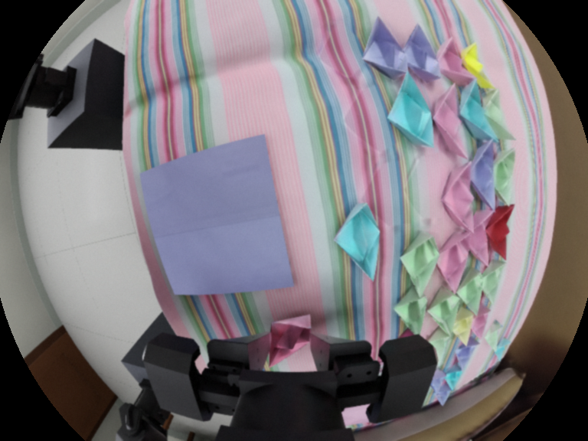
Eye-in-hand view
Prompt: The pink paper boat located at x=290, y=336 from the lavender paper square located at x=234, y=223, distance (cm)? A rough figure will do. Leave out the unit.
Response: 11

Prompt: The teal paper boat located at x=479, y=132 from the green paper boat located at x=412, y=315, distance (cm)? A rough figure will do. Leave out the unit.
Response: 22

Prompt: The point at x=413, y=404 from the point at x=357, y=155, distance (cm)? A rough figure will do. Leave out the unit.
Response: 20

Prompt: The point at x=409, y=387 from the point at x=332, y=187, distance (cm)? A rough figure will do. Leave out the unit.
Response: 16

